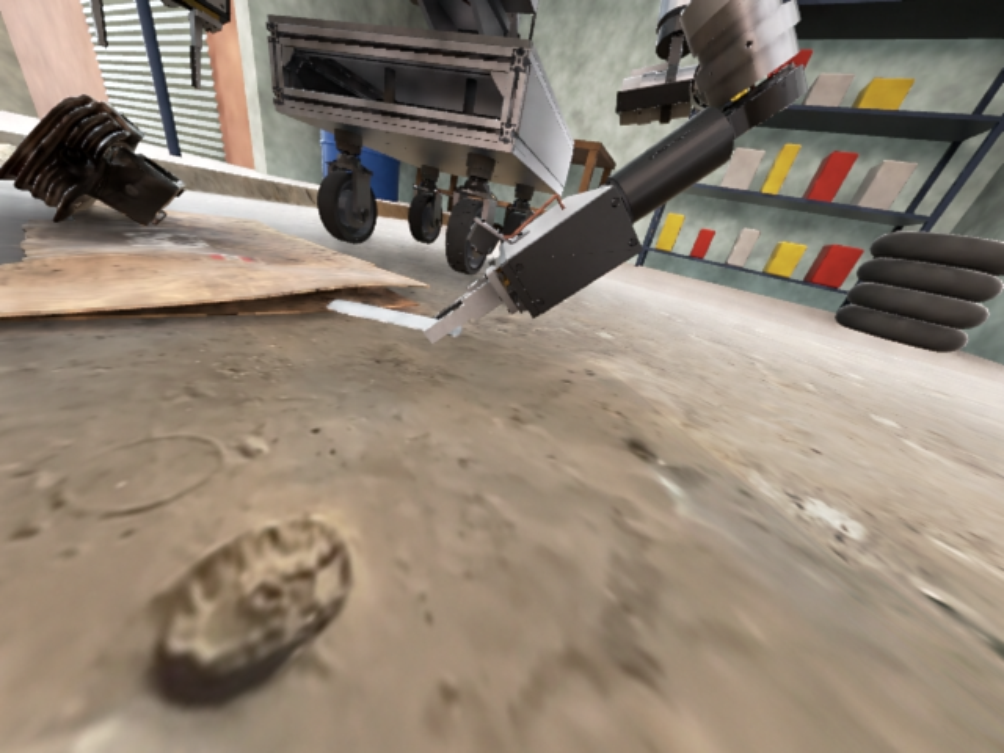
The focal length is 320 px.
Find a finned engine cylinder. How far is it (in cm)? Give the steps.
Pixel: (65, 163)
Edge pixels: (58, 222), (135, 125)
Size in the image = √((135 − 58)² + (222 − 125)²) = 124 px
Real size ≈ 19.0 cm
Depth = focal length × real size ÷ size in the image = 320 × 19.0 ÷ 124 = 49.0 cm
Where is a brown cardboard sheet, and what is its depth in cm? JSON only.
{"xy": [184, 269], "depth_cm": 38.3}
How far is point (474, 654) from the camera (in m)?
0.12
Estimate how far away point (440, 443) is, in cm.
22.3
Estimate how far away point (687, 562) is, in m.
0.17
